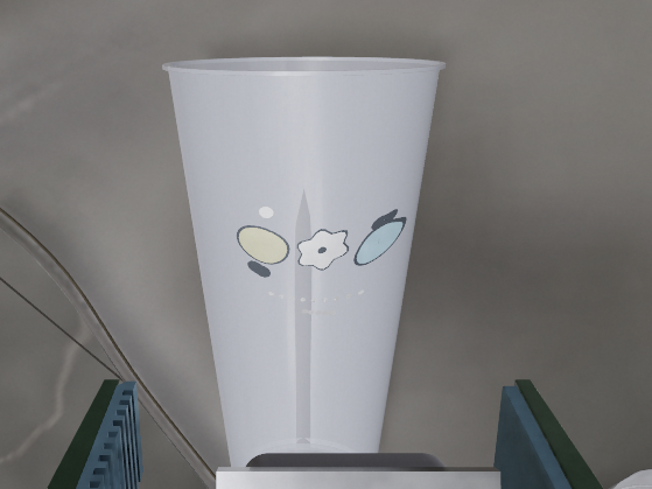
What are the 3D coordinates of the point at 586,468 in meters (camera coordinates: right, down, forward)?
(0.048, 0.041, 0.148)

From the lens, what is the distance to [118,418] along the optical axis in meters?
0.160

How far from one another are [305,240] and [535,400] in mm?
77

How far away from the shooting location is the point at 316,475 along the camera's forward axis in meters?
0.075

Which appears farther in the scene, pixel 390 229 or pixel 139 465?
pixel 390 229

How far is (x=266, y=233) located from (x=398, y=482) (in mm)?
147

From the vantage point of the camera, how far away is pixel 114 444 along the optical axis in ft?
0.499

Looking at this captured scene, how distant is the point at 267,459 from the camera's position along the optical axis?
0.290ft

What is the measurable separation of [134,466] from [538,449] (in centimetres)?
8.6

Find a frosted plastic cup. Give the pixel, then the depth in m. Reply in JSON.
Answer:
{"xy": [329, 144], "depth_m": 0.209}

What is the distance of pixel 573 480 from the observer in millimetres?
145

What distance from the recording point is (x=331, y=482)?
0.246 ft

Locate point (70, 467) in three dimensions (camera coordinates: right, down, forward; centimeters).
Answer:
(-4.7, 4.1, 14.4)

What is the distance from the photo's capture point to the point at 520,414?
0.166 metres

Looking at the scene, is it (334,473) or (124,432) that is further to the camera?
(124,432)

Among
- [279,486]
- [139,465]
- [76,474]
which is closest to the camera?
[279,486]

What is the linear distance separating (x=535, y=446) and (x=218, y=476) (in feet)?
0.319

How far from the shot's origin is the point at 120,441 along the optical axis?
157 mm
